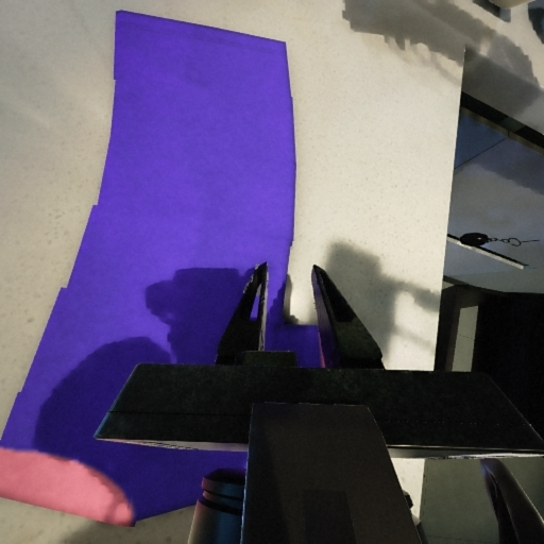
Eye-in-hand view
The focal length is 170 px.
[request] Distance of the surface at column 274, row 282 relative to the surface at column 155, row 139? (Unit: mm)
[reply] 159
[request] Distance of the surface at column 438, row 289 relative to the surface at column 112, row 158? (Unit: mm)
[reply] 337
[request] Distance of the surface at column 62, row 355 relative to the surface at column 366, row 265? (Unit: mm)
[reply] 256
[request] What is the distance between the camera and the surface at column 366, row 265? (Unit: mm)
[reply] 172
